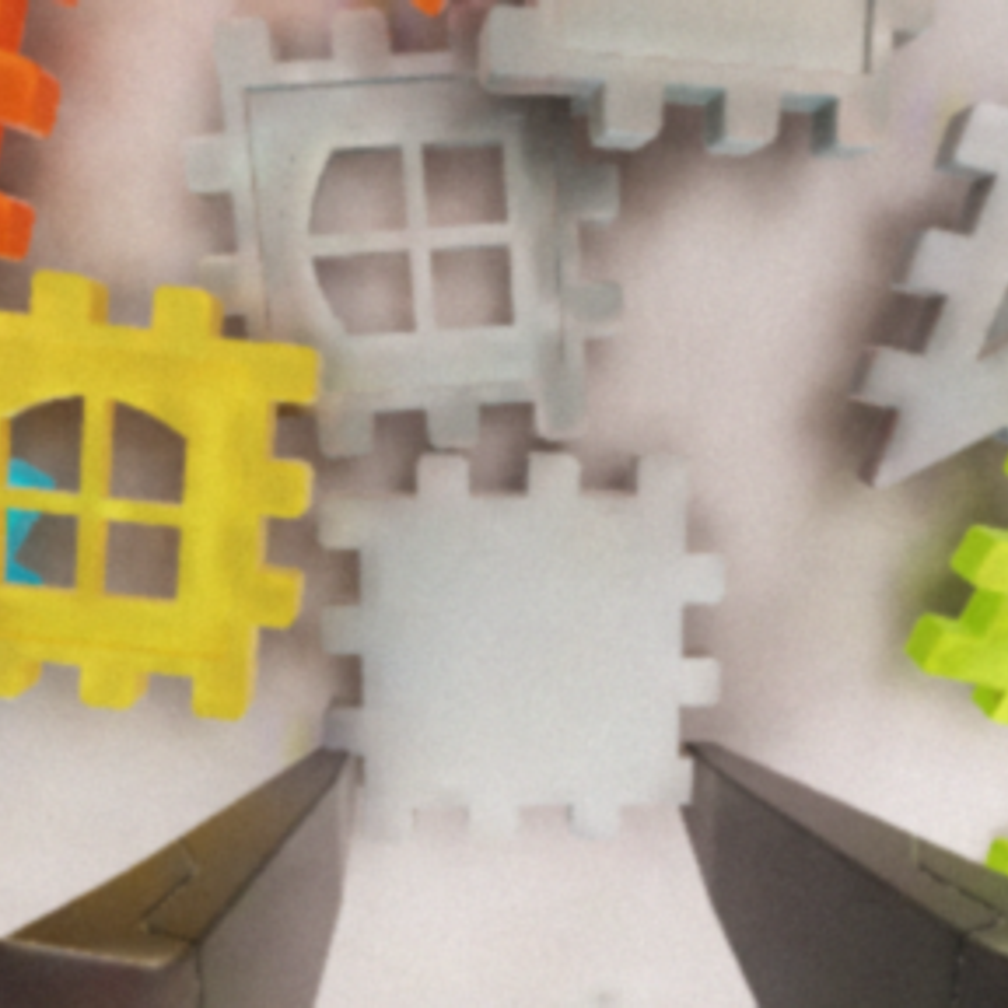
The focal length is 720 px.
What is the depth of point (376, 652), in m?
0.097
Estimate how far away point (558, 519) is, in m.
0.095
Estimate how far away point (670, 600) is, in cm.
9.7
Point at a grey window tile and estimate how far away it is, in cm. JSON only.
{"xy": [323, 120], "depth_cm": 9.0}
